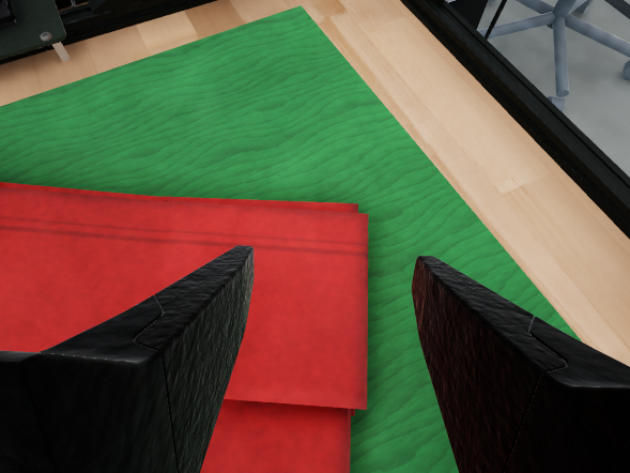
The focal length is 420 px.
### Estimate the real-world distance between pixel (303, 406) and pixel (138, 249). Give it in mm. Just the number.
82

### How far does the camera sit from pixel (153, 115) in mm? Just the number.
205

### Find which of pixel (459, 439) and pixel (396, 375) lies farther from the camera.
pixel (396, 375)

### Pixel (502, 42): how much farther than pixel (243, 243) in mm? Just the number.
1346

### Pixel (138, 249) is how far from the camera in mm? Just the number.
156

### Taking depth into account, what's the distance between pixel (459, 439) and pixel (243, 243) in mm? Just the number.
103

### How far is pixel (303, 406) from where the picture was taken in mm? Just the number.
141

